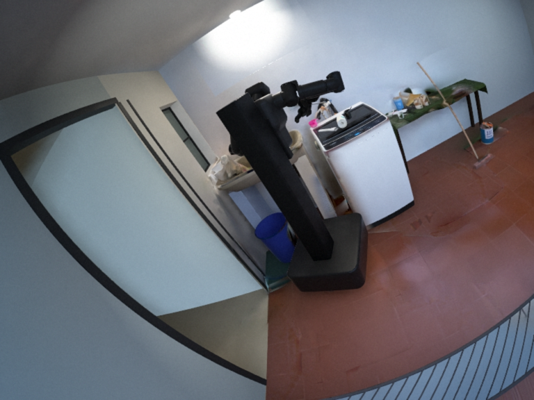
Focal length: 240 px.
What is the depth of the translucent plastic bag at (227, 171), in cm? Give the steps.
True span ~ 21.7 cm
Edge pixels: (221, 180), (236, 161)
Span in pixels = sqrt((236 - 221)**2 + (180 - 161)**2) = 24 px
Depth = focal length * true span / span in pixels = 240 * 21.7 / 24 = 217.0 cm
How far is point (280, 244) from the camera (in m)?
2.080
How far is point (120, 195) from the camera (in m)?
1.716
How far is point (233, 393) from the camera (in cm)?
106.6
